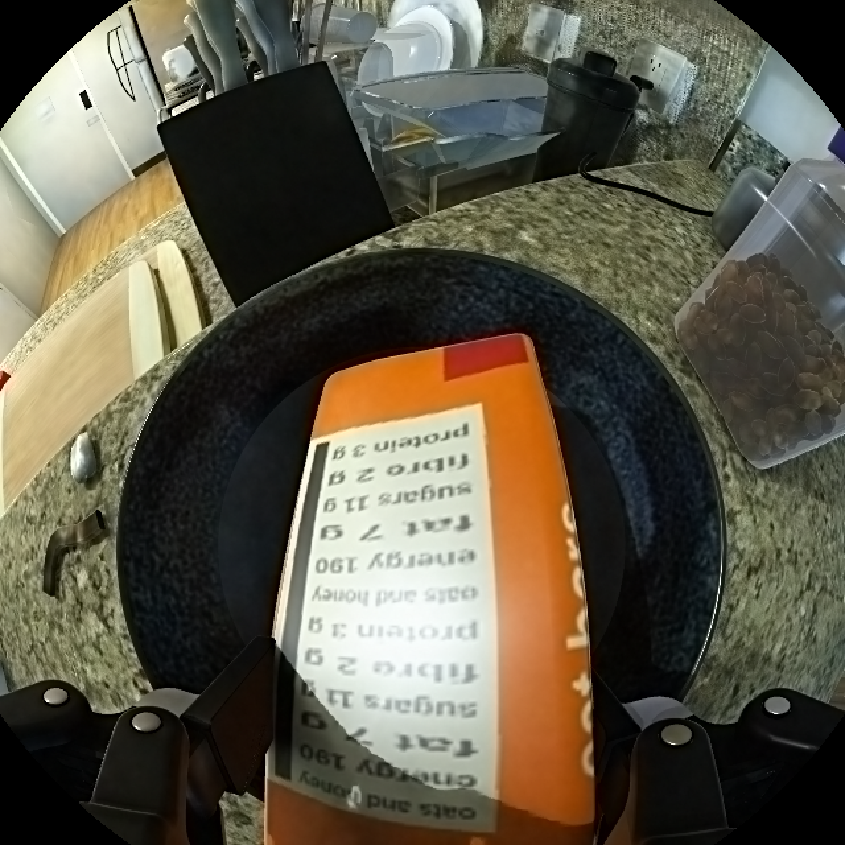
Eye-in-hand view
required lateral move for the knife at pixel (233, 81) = left
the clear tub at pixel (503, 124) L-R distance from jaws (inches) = right 3.4
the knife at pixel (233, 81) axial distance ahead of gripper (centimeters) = 3.4
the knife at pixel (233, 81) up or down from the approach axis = up
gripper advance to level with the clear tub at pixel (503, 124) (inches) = 6.0
